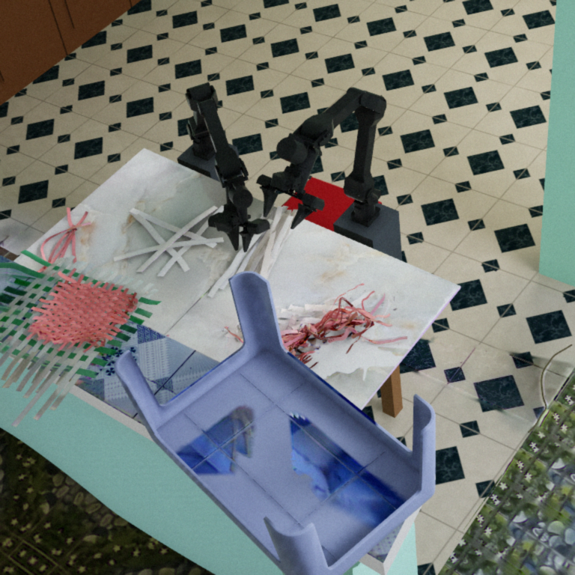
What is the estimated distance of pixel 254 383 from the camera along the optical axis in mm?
2596

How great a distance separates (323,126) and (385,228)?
514 mm

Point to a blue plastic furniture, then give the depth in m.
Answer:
(288,504), 2.344 m

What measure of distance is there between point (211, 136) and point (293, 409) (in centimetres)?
88.5

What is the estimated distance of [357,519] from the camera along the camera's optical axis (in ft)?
7.514

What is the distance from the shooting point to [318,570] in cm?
211.5

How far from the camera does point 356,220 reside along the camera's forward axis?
3.139 metres

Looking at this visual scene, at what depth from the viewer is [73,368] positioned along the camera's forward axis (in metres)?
2.723

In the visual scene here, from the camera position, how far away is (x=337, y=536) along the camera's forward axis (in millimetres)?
2269

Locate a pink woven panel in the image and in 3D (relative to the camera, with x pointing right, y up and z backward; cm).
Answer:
(35, 327), at (-66.9, -10.6, -283.3)

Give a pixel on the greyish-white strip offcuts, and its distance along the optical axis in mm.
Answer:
(292,314), 2918 mm

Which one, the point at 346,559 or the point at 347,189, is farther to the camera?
the point at 347,189

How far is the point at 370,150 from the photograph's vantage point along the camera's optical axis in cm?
298.2

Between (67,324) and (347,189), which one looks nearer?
(67,324)

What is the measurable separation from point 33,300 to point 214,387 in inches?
25.23

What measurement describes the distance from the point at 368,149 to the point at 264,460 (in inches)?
38.79

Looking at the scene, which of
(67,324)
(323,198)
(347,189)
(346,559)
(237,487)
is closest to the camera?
(346,559)

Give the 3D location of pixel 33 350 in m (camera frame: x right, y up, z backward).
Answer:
(-0.666, -0.164, -2.798)

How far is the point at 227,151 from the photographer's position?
2988 millimetres

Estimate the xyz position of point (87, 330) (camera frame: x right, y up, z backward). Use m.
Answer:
(-0.526, -0.113, -2.801)
